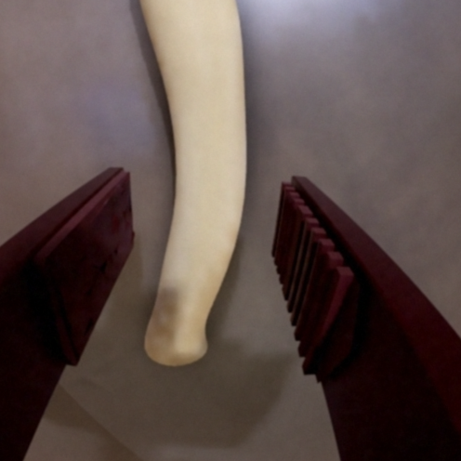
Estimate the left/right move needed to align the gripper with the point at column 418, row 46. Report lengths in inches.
4 right
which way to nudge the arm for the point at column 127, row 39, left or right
left
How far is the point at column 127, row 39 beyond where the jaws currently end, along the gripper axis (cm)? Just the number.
5
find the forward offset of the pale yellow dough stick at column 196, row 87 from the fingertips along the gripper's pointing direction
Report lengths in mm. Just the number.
23
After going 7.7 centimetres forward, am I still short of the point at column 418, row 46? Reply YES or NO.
NO
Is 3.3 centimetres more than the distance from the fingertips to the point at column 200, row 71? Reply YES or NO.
NO
